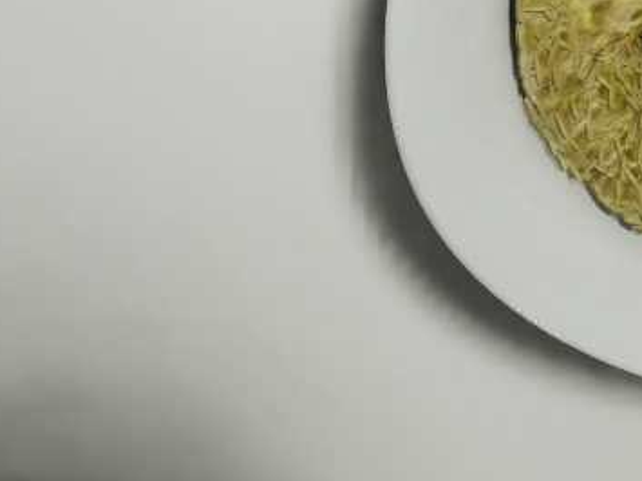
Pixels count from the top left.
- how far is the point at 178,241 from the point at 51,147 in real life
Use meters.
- 0.044m
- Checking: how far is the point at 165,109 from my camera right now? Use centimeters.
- 20.9cm
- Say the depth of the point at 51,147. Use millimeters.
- 206mm
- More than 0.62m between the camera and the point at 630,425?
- nope
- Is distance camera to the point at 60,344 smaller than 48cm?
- yep
